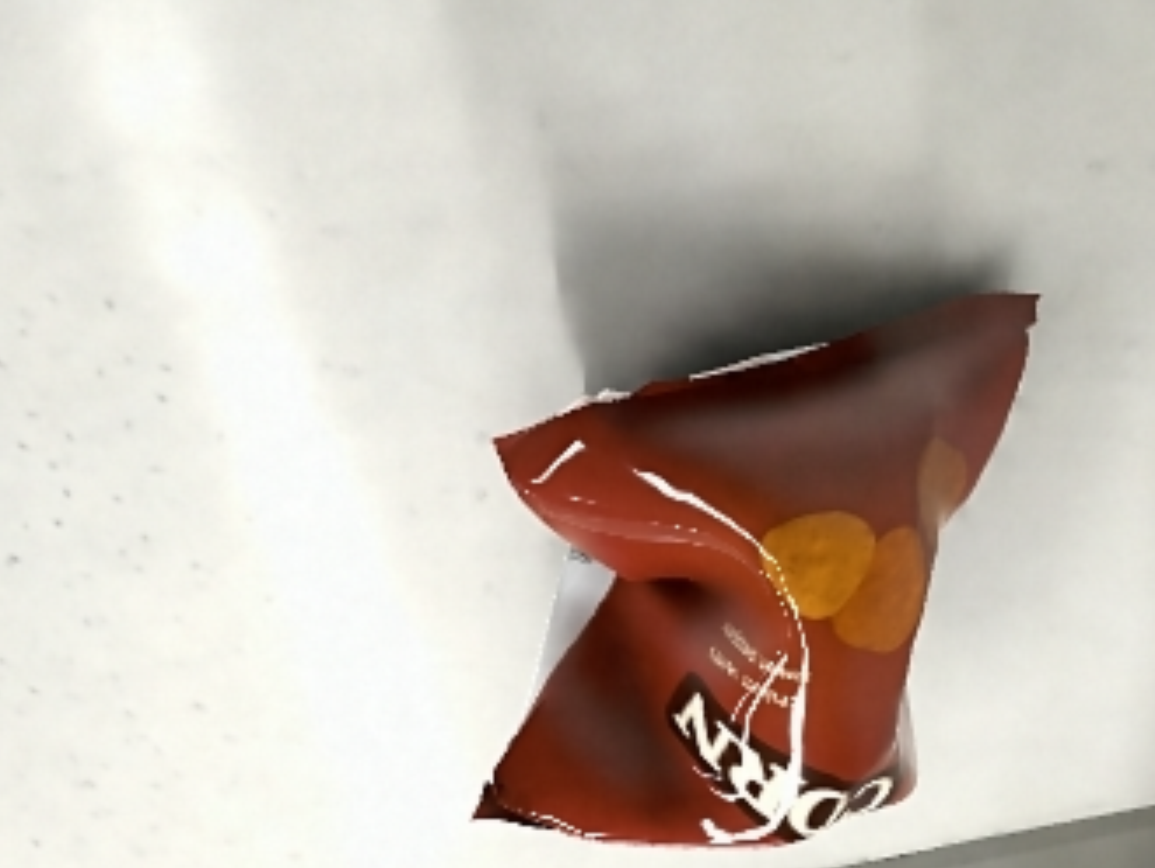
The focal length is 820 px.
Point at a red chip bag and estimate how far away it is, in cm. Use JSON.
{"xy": [778, 589], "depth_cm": 16.3}
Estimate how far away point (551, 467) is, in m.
0.169
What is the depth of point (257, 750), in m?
0.249
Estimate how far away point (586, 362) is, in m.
0.208
